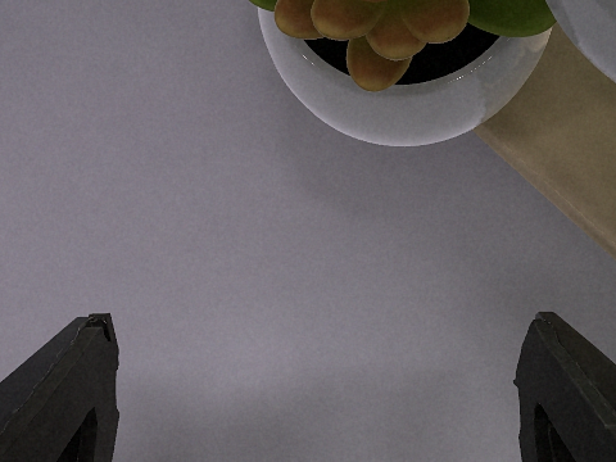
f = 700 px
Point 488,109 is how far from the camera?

About 14.5 cm.

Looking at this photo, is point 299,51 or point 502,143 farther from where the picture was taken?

My answer is point 502,143.

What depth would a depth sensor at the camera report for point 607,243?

It's roughly 16.6 cm from the lens.

